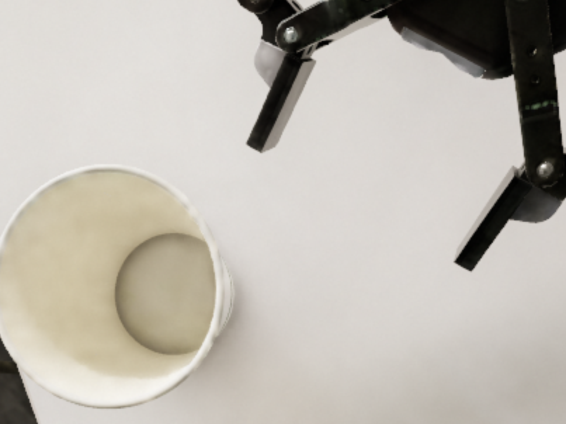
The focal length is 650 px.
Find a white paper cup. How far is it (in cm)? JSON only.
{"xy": [72, 259], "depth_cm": 28.8}
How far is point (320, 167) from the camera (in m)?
0.33
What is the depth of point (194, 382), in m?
0.34
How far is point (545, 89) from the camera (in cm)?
20.5
